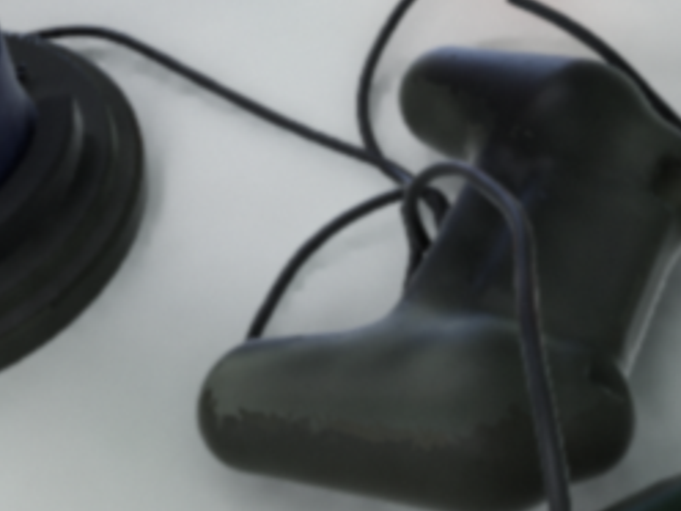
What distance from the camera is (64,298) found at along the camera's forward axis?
421 mm

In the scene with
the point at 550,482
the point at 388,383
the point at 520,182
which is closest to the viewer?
the point at 550,482

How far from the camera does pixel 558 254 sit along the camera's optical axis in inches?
14.51

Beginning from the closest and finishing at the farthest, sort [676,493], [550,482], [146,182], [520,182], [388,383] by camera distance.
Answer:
1. [550,482]
2. [676,493]
3. [388,383]
4. [520,182]
5. [146,182]

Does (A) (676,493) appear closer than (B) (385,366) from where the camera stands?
Yes

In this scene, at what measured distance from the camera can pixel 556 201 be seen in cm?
38.0

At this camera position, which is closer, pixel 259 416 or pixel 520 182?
pixel 259 416

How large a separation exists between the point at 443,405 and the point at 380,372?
2.0 centimetres

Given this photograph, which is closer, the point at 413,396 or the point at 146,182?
the point at 413,396

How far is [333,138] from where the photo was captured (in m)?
0.462

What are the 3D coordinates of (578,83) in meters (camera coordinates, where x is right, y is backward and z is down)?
(0.065, -0.391, -0.047)

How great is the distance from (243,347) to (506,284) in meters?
0.070

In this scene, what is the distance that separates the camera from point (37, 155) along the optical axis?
42.8cm

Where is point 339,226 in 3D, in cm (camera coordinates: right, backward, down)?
(0.0, -43.4, -0.9)

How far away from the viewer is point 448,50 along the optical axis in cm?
43.7

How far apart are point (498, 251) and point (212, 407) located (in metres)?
0.084

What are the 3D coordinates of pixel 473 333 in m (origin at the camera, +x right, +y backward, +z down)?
(0.032, -0.345, 0.019)

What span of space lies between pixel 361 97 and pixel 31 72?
0.111m

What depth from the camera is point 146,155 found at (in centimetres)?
47.1

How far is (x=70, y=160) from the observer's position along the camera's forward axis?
434mm

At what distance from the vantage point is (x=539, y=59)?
408 mm
